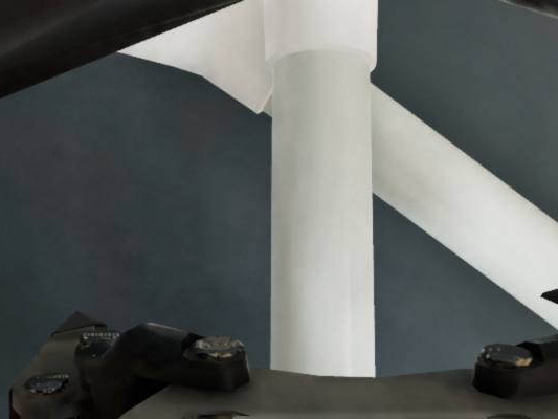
Give me the depth of the spot at (398, 411). (Unit: centimeters) ~10.0 cm
Work out whether the spot at (489, 236) or the spot at (132, 411) is the more distant one. the spot at (489, 236)
As seen in the photo, which lies farther from the camera: the spot at (196, 380) or the spot at (123, 51)? the spot at (123, 51)
What distance separates the spot at (173, 369) from the camera? (Unit: centimeters) ~10.9 cm
I want to know how far the spot at (417, 390) is from the spot at (132, 411). (Unit: centimeters) ~4.1 cm
How much is the distance from the spot at (398, 411) to the spot at (196, 380)? (Unit: centimeters) ~2.9 cm
what depth is the spot at (417, 390) at
(Unit: centimeters) ~10.8 cm
